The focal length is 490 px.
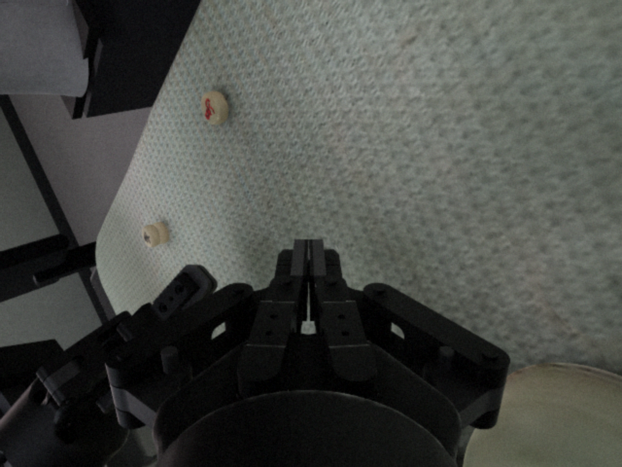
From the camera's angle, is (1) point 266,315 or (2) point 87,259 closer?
(1) point 266,315

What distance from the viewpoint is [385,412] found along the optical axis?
0.100 meters

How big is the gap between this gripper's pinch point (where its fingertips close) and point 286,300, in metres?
0.051

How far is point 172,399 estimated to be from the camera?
13.4 cm

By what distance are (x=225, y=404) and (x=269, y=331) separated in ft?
0.090

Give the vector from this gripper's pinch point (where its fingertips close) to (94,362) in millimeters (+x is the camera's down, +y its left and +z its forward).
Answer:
(60, 124, 54)

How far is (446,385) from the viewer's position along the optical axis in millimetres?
148

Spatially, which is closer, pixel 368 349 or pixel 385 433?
pixel 385 433

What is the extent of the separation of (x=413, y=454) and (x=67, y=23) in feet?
1.868

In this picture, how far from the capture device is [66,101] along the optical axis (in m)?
0.625

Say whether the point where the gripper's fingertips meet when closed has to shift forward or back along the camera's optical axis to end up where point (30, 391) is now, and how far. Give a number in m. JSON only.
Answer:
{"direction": "forward", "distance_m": 0.088}

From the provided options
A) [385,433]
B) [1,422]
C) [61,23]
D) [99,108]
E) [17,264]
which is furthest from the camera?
[17,264]

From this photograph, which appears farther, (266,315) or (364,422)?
(266,315)

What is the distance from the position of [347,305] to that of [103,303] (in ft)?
5.829

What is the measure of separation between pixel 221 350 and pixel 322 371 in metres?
0.053

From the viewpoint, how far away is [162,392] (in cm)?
14.5

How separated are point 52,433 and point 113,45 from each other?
1.313ft

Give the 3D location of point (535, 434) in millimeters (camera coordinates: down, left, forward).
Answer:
(85, -95, 205)

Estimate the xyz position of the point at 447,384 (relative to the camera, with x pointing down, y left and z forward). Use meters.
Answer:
(0.046, -0.042, 0.148)

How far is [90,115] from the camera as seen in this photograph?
62.6 cm

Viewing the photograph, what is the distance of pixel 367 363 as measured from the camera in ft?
0.441

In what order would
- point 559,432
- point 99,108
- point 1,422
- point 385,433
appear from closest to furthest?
1. point 385,433
2. point 559,432
3. point 1,422
4. point 99,108

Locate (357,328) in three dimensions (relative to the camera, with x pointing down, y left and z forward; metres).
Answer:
(0.030, -0.015, 0.153)

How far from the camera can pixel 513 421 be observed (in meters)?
0.217

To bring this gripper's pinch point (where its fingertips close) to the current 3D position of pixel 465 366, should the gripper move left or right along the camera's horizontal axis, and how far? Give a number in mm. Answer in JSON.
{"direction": "right", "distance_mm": 49}

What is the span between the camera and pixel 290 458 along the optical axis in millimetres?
85

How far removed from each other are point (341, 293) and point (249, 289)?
0.114 ft
